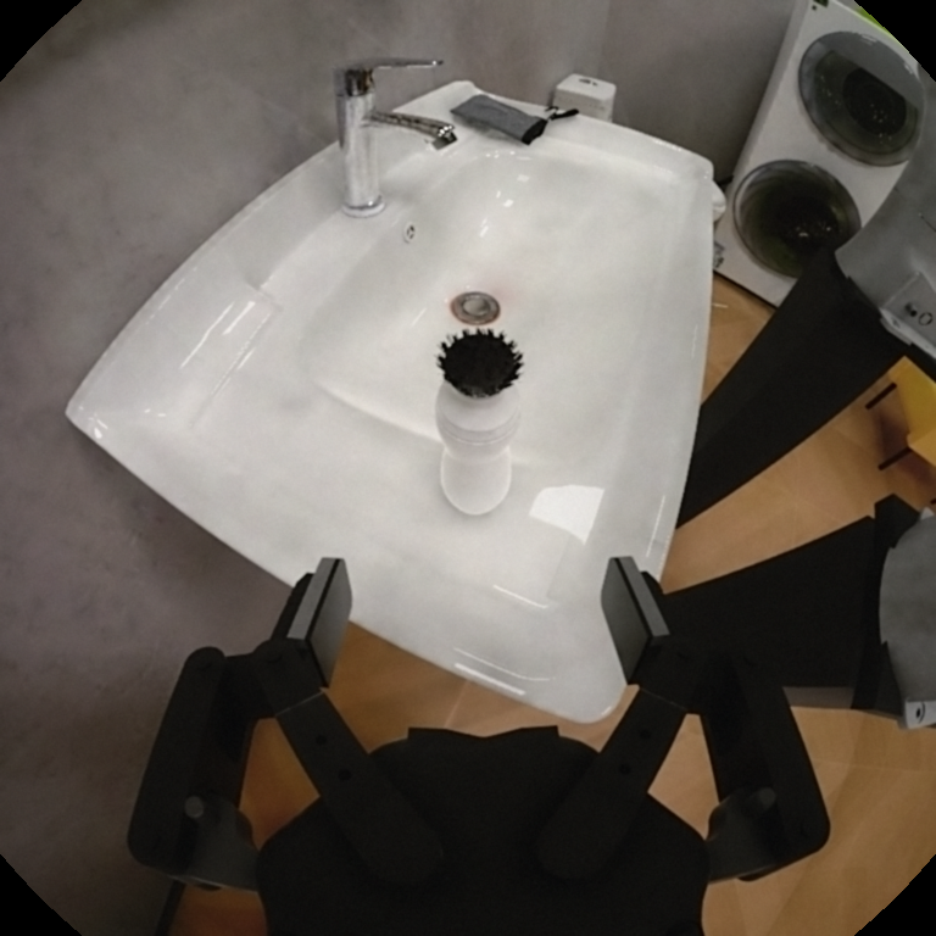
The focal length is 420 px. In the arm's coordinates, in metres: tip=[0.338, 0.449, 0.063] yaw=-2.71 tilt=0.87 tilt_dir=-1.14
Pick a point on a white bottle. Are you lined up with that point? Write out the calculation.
White bottle: pixel (488, 482)
Where the gripper would land if lowered vertically: (472, 601)
Gap right in the picture: about 0.008 m
Gap up in the picture: about 0.061 m
Picture right, in the arm's axes = (cos(yaw), sin(yaw)) = (cos(-2.71), sin(-2.71)) = (-0.908, -0.418)
Picture up, in the arm's axes = (-sin(yaw), cos(yaw)) = (0.418, -0.908)
Move = gap right * picture right + gap up * picture up = 0.008 * (-0.908, -0.418) + 0.061 * (0.418, -0.908) = (0.018, -0.059) m
New position = tip + move = (0.338, 0.449) + (0.018, -0.059) = (0.356, 0.390) m
Length of the move = sqrt(0.018^2 + (-0.059)^2) = 0.062 m
Lined up (within 0.02 m)? 0.062 >= 0.02, so no
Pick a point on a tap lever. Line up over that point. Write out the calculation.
Tap lever: pixel (357, 72)
Where the gripper would land if lowered vertically: (472, 601)
Gap right in the picture: about -0.111 m
Gap up in the picture: about 0.426 m
Picture right, in the arm's axes = (cos(yaw), sin(yaw)) = (cos(-2.71), sin(-2.71)) = (-0.908, -0.418)
Picture up, in the arm's axes = (-sin(yaw), cos(yaw)) = (0.418, -0.908)
Move = gap right * picture right + gap up * picture up = -0.111 * (-0.908, -0.418) + 0.426 * (0.418, -0.908) = (0.279, -0.340) m
New position = tip + move = (0.338, 0.449) + (0.279, -0.340) = (0.617, 0.109) m
Length of the move = sqrt(0.279^2 + (-0.340)^2) = 0.440 m
Lined up before the move (within 0.02 m)? 0.440 >= 0.02, so no
